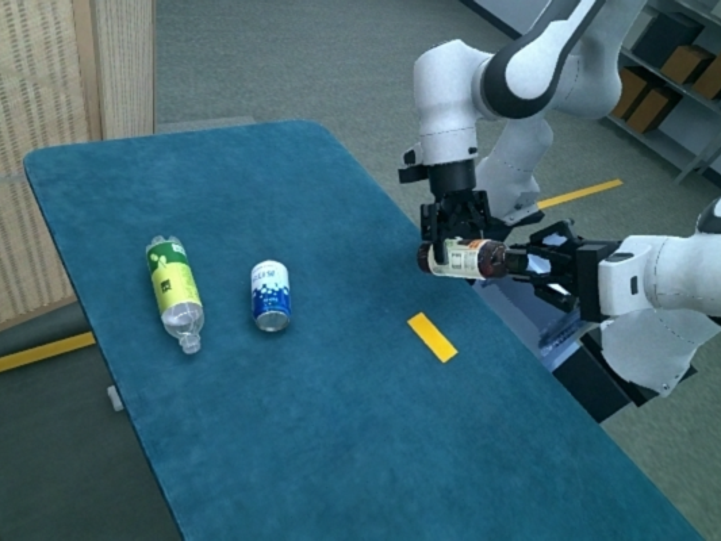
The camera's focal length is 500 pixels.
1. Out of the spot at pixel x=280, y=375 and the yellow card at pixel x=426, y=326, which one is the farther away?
That's the yellow card at pixel x=426, y=326.
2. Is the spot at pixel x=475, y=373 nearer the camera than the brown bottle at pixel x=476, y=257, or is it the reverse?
The nearer one is the brown bottle at pixel x=476, y=257.
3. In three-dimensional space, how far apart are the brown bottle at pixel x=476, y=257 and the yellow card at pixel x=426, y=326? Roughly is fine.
They're about 23cm apart.
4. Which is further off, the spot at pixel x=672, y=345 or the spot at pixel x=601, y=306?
I think the spot at pixel x=672, y=345.
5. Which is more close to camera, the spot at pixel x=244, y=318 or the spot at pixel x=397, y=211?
Going with the spot at pixel x=244, y=318.
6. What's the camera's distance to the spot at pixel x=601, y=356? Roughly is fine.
Around 105cm.
